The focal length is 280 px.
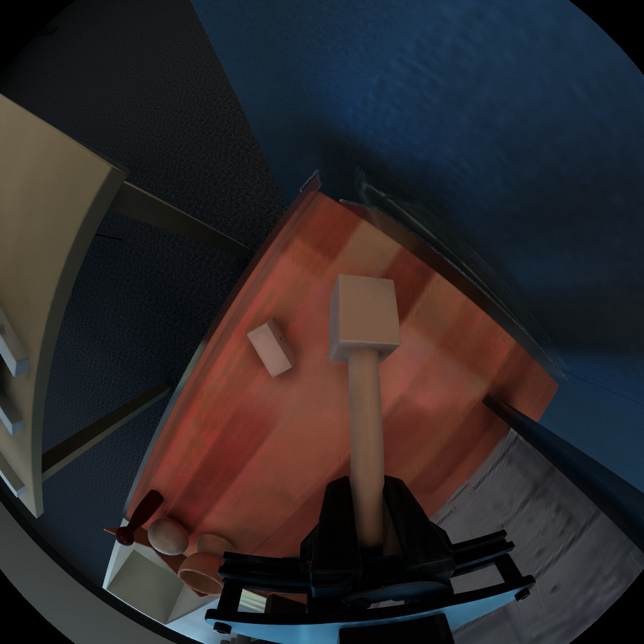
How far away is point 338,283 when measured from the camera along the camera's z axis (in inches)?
4.76

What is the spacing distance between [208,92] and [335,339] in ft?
3.240

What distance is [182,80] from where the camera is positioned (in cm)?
62.8

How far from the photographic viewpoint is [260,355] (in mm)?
154

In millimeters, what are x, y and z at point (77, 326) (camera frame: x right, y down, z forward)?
(-868, 17, 724)

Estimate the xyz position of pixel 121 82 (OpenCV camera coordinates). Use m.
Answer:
(-0.812, -0.973, 0.618)

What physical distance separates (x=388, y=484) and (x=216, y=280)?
0.705 m

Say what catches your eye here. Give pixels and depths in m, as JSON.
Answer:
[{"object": "dark red wooden pin", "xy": [152, 500], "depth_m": 0.184}, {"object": "white block", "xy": [275, 358], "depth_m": 0.154}, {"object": "white ball", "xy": [167, 530], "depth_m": 0.176}, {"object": "beige wooden toy", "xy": [361, 304], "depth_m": 0.117}]

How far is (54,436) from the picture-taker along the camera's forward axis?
0.782 meters

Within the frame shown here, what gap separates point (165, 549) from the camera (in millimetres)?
164

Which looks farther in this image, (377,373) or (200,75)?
(200,75)

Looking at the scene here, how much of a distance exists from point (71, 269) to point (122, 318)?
2.294 feet

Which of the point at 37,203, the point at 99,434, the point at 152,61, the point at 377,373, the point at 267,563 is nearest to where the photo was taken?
the point at 267,563

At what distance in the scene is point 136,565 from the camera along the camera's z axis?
1.097ft

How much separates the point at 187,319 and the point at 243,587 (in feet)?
2.461

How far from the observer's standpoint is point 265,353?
15.4 centimetres

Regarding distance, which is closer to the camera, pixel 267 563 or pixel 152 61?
pixel 267 563

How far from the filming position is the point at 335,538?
6.8 cm
